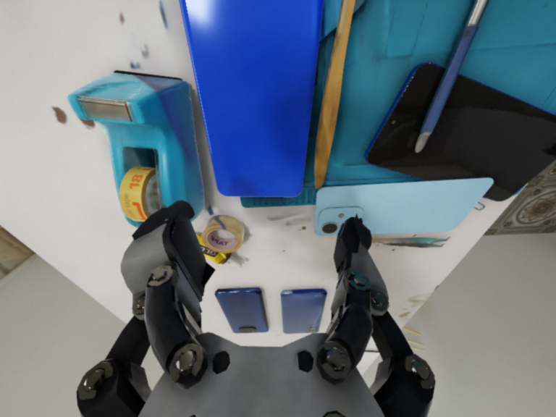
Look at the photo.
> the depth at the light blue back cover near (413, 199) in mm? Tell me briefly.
About 191 mm from the camera.
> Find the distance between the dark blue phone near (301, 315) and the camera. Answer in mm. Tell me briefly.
345 mm from the camera.
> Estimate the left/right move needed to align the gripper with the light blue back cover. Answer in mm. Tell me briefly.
144 mm right, roughly.
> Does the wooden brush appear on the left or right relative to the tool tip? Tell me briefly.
Going by the photo, right.
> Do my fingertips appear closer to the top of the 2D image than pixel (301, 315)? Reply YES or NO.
YES.
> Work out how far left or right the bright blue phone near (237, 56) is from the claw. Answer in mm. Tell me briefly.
Best guess: 18 mm left.
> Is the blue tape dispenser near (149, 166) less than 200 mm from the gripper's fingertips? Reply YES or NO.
YES.
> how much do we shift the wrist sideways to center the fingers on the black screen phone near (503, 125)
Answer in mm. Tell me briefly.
It's 185 mm right.
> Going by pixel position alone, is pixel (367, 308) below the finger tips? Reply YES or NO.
YES.
